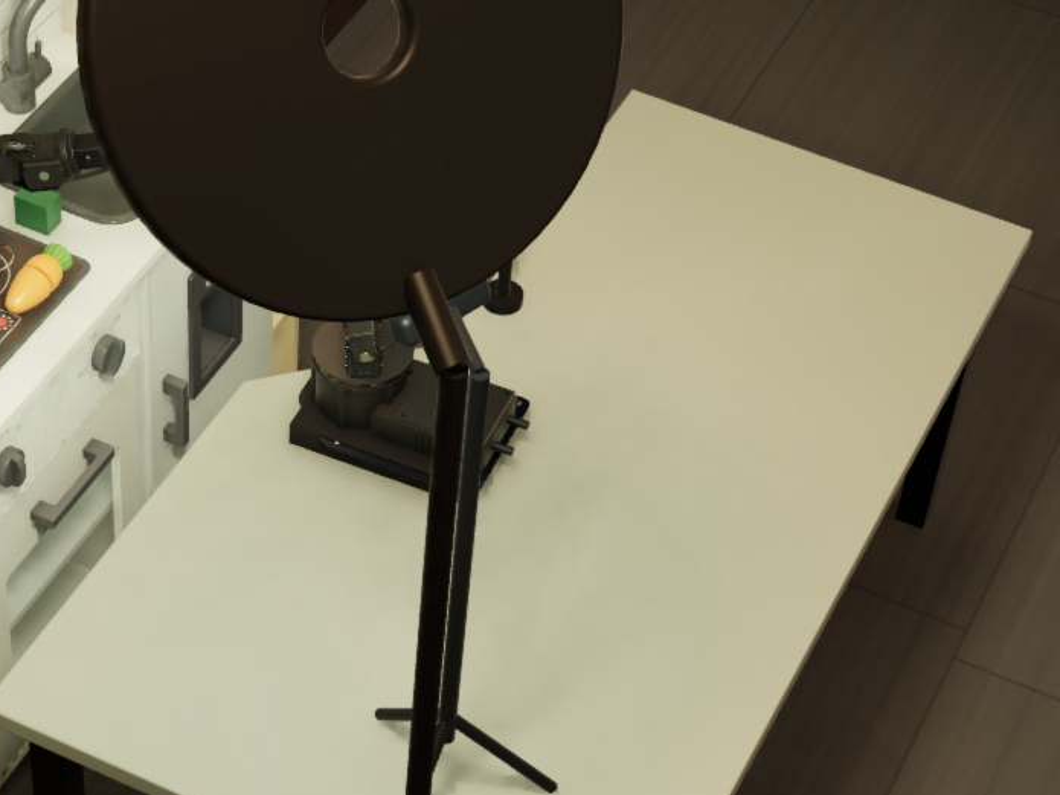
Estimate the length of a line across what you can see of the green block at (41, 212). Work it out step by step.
Actual size ≈ 4.5 cm
Endpoints: (15, 210), (60, 214)
Size in pixels = √((60 - 15)² + (214 - 210)²) = 45 px
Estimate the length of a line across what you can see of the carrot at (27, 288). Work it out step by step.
Actual size ≈ 4.8 cm
Endpoints: (7, 309), (42, 274)
Size in pixels = √((42 - 7)² + (309 - 274)²) = 49 px
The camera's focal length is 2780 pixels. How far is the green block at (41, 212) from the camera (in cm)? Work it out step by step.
Distance from the camera = focal length × actual size / size in pixels = 2780 × 4.5 / 45 = 278.0 cm
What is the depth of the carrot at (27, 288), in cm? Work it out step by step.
Distance from the camera = focal length × actual size / size in pixels = 2780 × 4.8 / 49 = 272.3 cm
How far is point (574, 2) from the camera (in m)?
1.653
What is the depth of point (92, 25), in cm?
152.3
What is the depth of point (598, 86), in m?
1.672
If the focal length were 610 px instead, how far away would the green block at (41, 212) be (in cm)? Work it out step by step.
Distance from the camera = focal length × actual size / size in pixels = 610 × 4.5 / 45 = 61.0 cm
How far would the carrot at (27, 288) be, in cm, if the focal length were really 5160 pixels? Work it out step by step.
Distance from the camera = focal length × actual size / size in pixels = 5160 × 4.8 / 49 = 505.5 cm
